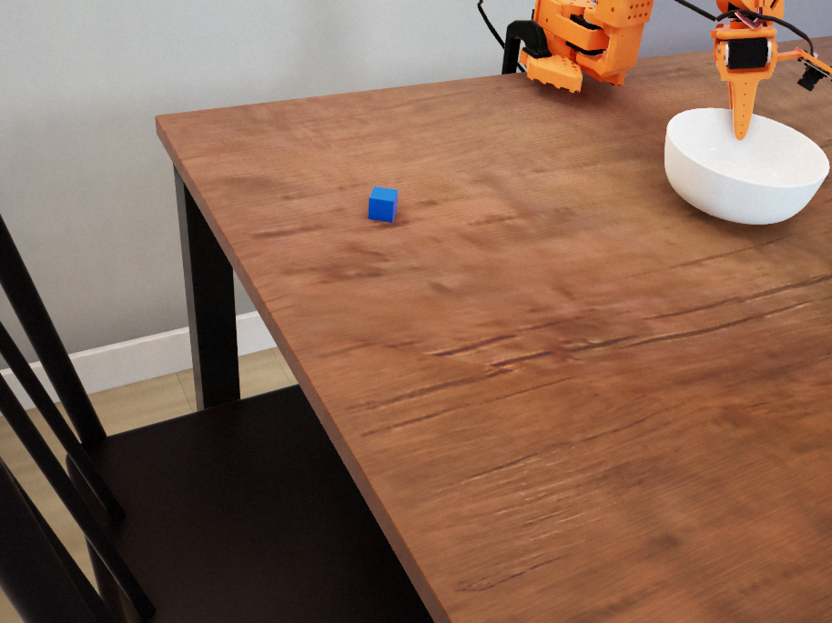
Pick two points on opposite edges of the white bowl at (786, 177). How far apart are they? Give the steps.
Real size ≈ 12.5 cm
Edges: (664, 152), (821, 183)
Size in pixels = √((821 - 664)² + (183 - 152)²) = 160 px
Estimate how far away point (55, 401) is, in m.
1.50
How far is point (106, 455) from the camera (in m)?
0.84
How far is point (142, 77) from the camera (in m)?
1.29
